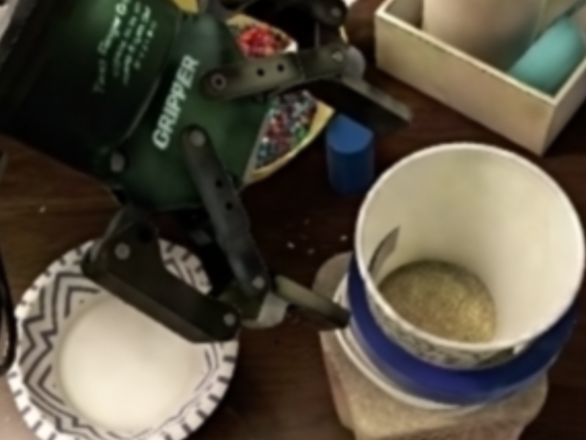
Q1. Could you estimate how far pixel column 282, row 27 is from the camera, in centimetres? Round it.
A1. approximately 40 centimeters

Q2. Please determine how far apart pixel column 447, row 11 and pixel column 235, row 159 are. In centimetres, please. Round it.
A2. approximately 30 centimeters

Q3. Tell me the distance from the viewpoint to pixel column 455, row 383. In centimetres, please. Round it.
A3. approximately 41 centimeters

Q4. Would you say pixel column 513, row 334 sits under 62 centimeters away from the camera? Reply YES or NO.
A4. YES

Q5. Pixel column 235, row 159: less than 60 centimeters from camera? Reply YES or NO.
A5. YES

Q6. Work out whether pixel column 492, row 315 or pixel column 447, row 11 is the more distant one.
A6. pixel column 447, row 11

Q7. In this picture, how far from the camera is pixel column 554, row 157, in centimetres? Round it.
A7. approximately 65 centimeters

